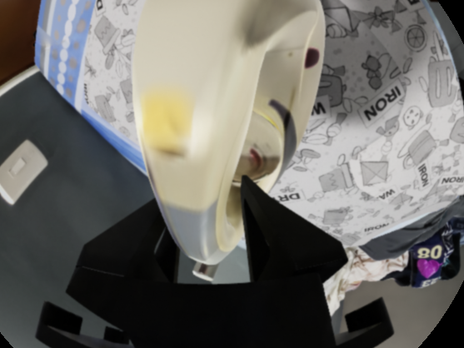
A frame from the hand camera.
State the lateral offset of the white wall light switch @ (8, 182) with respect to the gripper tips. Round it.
Left by 36 centimeters.
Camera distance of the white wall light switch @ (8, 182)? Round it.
19 centimeters.
